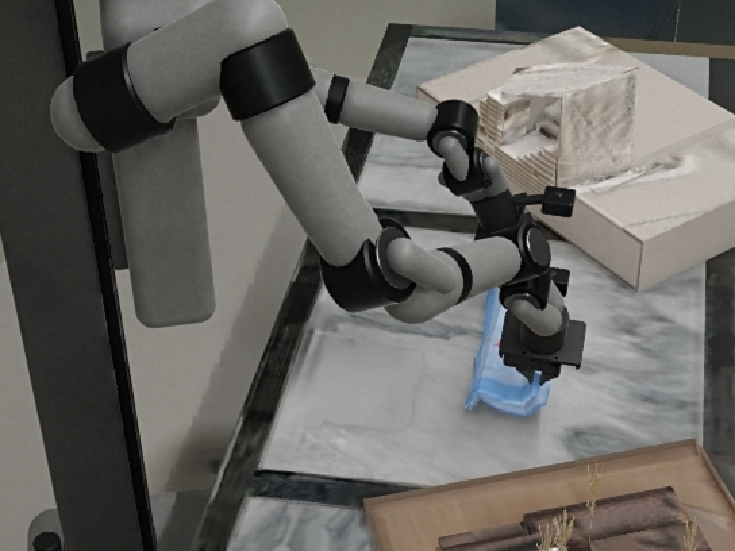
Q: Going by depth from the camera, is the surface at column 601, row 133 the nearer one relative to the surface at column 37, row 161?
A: No
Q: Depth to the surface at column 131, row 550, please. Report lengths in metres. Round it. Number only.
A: 2.0
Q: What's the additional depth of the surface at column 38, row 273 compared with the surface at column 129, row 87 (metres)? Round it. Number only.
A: 0.3
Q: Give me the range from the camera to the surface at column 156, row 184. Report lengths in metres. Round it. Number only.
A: 1.6
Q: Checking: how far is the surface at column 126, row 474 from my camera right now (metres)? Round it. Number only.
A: 1.9
